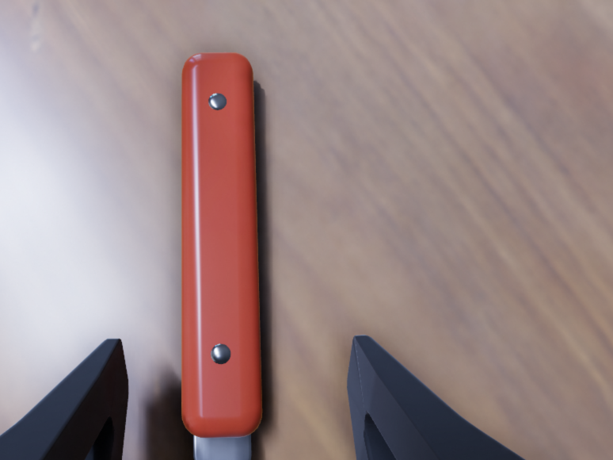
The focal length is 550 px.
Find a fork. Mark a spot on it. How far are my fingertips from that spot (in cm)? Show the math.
Where the fingertips would meet: pixel (237, 360), depth ≈ 11.1 cm
Fork: pixel (205, 299), depth ≈ 11.7 cm
Ahead = object depth − fingertip depth = 11.7 − 11.1 = 0.6 cm
Right of the fingertips ≈ -0.7 cm
Down from the fingertips ≈ -1.2 cm
Straight-line distance = √(ahead² + right² + down²) = √(0.6² + (-0.7)² + (-1.2)²) = 1.5 cm
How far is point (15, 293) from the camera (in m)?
0.128
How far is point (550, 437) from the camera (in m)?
0.122
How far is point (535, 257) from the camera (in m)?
0.130
